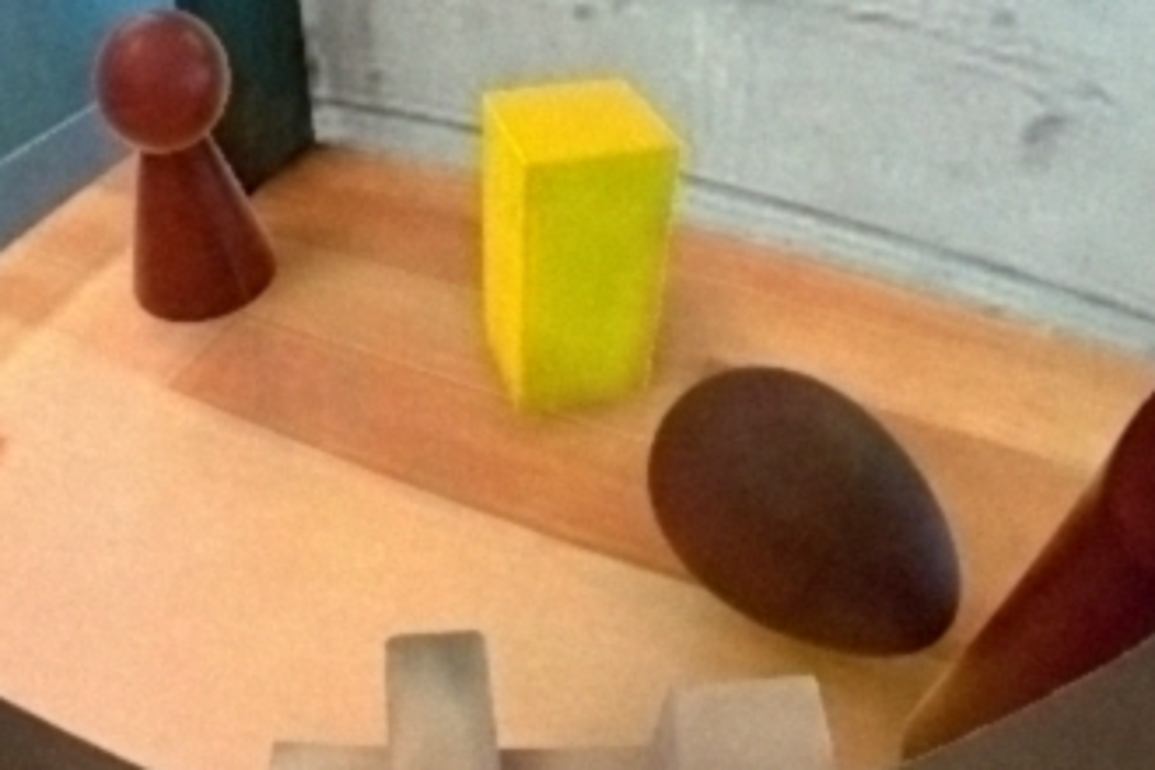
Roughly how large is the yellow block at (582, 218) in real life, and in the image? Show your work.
True size ≈ 6.4 cm
Endpoints: (582, 84), (582, 401)
Size in pixels = 401 − 84 = 317 px
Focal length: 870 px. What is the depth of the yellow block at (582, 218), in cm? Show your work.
Distance from the camera = focal length × true size / size in pixels = 870 × 6.4 / 317 = 17.6 cm
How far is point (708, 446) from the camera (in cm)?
12.7
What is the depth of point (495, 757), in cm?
7.6
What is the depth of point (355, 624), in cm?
14.2
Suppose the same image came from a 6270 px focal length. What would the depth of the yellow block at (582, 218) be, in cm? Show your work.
Distance from the camera = focal length × true size / size in pixels = 6270 × 6.4 / 317 = 126.6 cm
